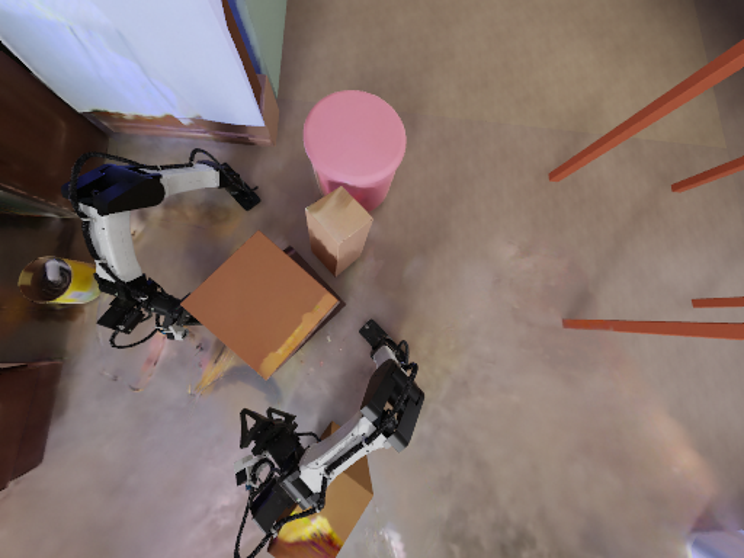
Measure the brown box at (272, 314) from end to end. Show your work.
True size ≈ 29.4 cm
Opposite edges: (219, 267), (303, 341)
Size in the image = √((303 - 219)² + (341 - 267)²) = 112 px
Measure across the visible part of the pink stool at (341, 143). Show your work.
True size ≈ 29.0 cm
Opposite edges: (304, 131), (399, 162)
Size in the image = √((399 - 304)² + (162 - 131)²) = 100 px
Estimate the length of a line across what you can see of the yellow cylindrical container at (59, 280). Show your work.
True size ≈ 13.7 cm
Opposite edges: (59, 302), (61, 258)
Size in the image = √((61 - 59)² + (302 - 258)²) = 44 px
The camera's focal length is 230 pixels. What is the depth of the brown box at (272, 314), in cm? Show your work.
Depth = focal length × true size / size in the image = 230 × 29.4 / 112 = 60.4 cm
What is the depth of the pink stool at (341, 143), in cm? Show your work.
Depth = focal length × true size / size in the image = 230 × 29.0 / 100 = 66.7 cm
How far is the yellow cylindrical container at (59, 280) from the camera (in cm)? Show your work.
Depth = focal length × true size / size in the image = 230 × 13.7 / 44 = 71.6 cm
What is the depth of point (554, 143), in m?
1.036
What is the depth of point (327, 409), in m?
0.782
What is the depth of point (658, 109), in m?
0.653
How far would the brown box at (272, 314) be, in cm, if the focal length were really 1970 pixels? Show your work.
Depth = focal length × true size / size in the image = 1970 × 29.4 / 112 = 517.1 cm
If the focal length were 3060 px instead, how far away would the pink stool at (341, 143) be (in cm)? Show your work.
Depth = focal length × true size / size in the image = 3060 × 29.0 / 100 = 887.4 cm
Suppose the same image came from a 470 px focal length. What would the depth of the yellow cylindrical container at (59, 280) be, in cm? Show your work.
Depth = focal length × true size / size in the image = 470 × 13.7 / 44 = 146.3 cm
